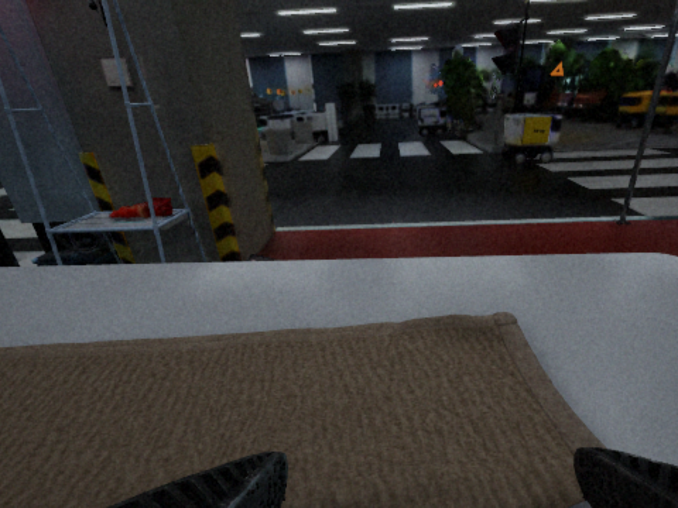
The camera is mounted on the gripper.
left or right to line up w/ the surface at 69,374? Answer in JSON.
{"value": "left"}
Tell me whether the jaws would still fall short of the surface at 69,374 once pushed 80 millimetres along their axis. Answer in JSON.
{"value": true}
